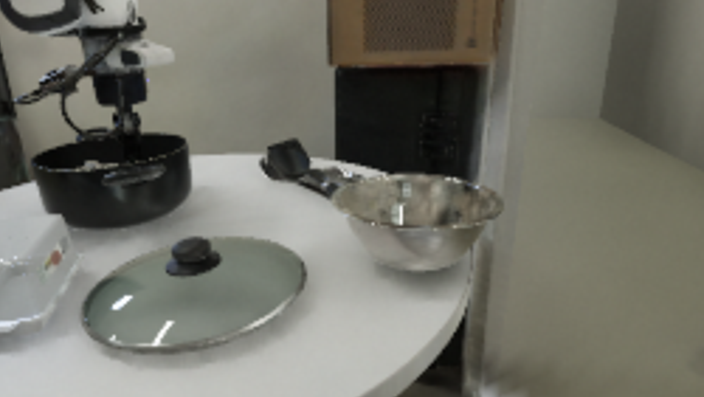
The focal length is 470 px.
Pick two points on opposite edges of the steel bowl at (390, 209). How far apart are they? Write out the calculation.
Physical size ≈ 14.5 cm
Opposite edges: (349, 222), (486, 222)
Size in the image = 486 − 349 = 137 px
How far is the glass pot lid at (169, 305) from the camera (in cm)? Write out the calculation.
Physical size ≈ 23.6 cm
Opposite edges: (90, 337), (298, 254)
Size in the image = √((298 − 90)² + (337 − 254)²) = 224 px
Depth = focal length × physical size ÷ size in the image = 470 × 23.6 ÷ 224 = 49.5 cm
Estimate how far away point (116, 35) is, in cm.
65.0
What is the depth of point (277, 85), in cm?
188.0
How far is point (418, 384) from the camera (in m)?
1.386
